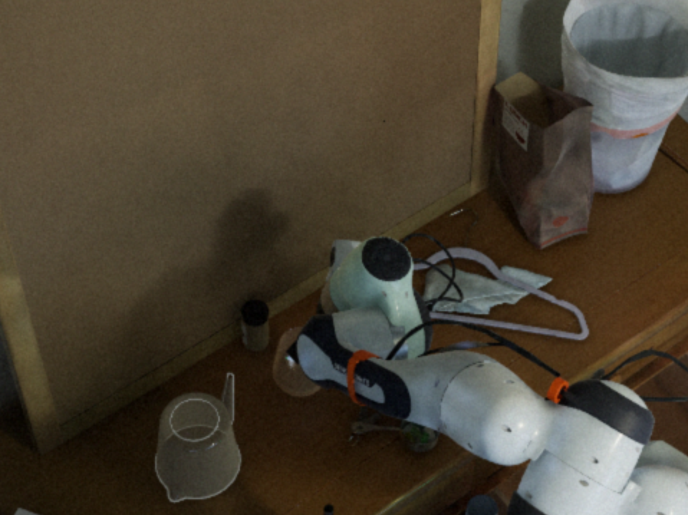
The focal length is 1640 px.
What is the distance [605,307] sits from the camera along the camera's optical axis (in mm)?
2725

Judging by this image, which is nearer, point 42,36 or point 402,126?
point 42,36

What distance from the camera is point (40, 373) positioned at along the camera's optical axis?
7.873ft

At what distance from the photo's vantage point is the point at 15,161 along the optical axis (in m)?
2.090

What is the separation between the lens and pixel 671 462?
7.031ft

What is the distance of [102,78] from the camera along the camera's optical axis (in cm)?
209.4

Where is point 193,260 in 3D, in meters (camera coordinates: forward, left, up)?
(2.464, 0.226, -0.004)

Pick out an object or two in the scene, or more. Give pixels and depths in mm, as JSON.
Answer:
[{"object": "steel measuring cups", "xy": [356, 428], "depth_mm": 2549}, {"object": "white hanger", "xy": [476, 257], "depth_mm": 2765}, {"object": "white bin", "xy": [618, 46], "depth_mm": 2817}, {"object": "translucent plastic container", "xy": [198, 466], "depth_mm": 2437}, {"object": "brown paper bag", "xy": [533, 116], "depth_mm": 2780}]

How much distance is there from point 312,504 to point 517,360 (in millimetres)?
422

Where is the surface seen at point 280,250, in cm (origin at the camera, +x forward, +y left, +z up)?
(259.4, 10.0, 1.1)

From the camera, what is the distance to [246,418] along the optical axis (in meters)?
2.583

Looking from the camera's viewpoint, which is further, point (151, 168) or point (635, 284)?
point (635, 284)

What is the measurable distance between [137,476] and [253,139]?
558 millimetres

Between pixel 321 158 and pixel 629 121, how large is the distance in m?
0.540

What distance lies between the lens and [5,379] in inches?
100.46

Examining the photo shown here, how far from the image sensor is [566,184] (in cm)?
271.2

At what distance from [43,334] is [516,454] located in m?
0.773

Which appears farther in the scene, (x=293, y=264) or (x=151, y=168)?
(x=293, y=264)
